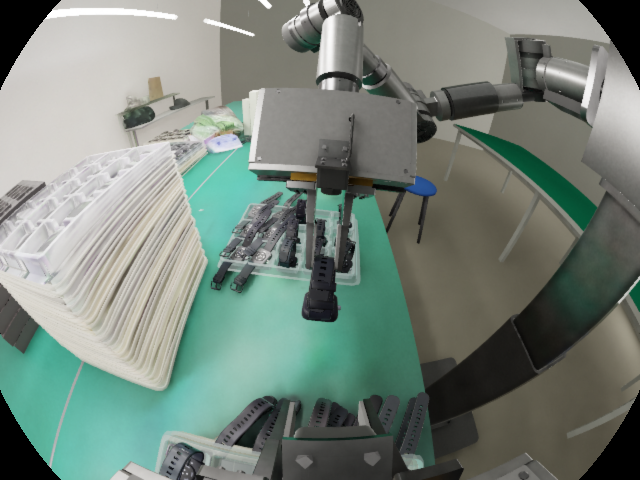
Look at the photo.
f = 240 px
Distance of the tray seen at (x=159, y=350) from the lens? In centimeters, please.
28.4

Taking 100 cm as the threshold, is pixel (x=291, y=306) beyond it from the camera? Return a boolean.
false

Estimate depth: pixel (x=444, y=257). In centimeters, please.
167.7

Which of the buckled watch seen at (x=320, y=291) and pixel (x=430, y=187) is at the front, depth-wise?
buckled watch seen at (x=320, y=291)

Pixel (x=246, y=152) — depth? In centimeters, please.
101.9

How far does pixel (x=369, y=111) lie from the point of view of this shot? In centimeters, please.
19.7

